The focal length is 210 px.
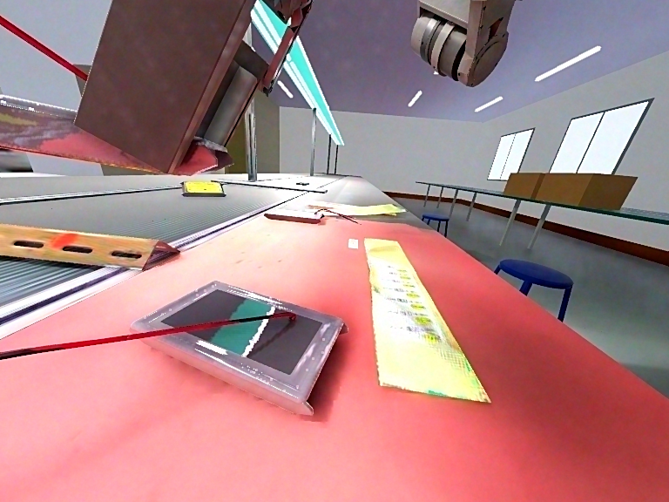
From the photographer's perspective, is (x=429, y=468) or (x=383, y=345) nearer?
(x=429, y=468)

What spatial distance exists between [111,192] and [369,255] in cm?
72.4

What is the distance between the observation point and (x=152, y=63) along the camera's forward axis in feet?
0.185

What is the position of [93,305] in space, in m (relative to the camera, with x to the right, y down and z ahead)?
(-0.175, 0.039, 0.153)

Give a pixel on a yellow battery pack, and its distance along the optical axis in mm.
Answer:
[212,192], 652 mm

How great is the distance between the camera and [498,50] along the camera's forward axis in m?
0.305

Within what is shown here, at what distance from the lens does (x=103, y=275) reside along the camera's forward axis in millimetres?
191

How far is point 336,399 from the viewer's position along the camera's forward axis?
0.106m

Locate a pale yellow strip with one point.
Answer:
(364,209)

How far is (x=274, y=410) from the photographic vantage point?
3.87 inches

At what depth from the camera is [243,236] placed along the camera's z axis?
0.323 metres

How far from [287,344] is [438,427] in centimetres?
8.2

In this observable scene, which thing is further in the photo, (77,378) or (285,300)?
(285,300)

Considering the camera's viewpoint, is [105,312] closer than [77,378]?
No

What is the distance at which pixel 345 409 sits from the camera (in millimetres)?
102

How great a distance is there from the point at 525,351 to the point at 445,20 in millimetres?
457

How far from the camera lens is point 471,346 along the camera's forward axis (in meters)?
0.148

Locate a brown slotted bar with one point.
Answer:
[100, 253]

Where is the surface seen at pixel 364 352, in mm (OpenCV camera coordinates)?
(19, 65, 135)

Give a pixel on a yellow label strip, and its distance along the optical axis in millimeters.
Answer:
(422, 344), 143 millimeters

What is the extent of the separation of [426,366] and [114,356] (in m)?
0.177
